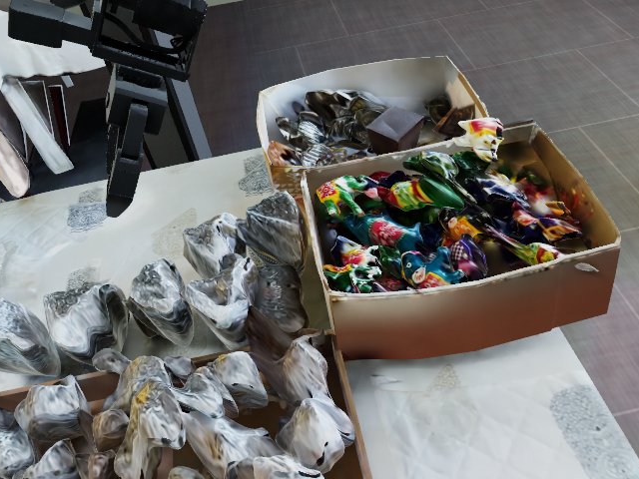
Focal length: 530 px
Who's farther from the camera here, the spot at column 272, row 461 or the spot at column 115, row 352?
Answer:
the spot at column 115, row 352
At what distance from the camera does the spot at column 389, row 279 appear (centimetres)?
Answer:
~70.8 cm
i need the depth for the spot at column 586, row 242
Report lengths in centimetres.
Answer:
~70.2 cm
